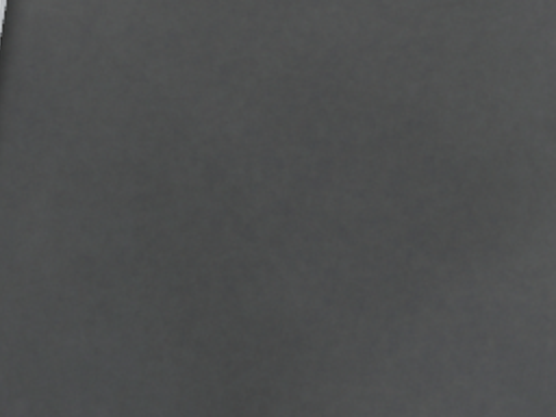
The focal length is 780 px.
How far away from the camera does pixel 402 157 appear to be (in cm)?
31.0

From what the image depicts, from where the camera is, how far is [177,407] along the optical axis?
32.1cm

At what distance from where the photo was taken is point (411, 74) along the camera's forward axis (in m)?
0.31

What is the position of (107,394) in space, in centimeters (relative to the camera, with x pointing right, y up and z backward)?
(-6.6, -7.2, -32.3)

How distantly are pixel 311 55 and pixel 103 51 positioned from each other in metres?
0.08

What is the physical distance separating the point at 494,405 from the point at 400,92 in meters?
0.13

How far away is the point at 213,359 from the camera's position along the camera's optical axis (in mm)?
319

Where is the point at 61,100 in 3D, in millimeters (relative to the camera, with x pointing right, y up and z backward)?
(-85, 43, -318)

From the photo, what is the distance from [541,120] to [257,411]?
163mm

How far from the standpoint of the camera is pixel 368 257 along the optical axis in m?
0.31

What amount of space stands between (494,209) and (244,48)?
0.12 meters

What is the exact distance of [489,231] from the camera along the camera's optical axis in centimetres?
30.9

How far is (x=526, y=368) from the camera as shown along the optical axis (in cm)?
31.1

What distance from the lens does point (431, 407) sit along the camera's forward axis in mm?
315

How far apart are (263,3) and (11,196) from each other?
4.93 inches

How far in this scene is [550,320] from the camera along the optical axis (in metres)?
0.31

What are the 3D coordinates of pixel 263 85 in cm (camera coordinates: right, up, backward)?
(-0.6, 4.9, -31.2)

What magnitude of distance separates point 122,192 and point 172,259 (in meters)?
0.03
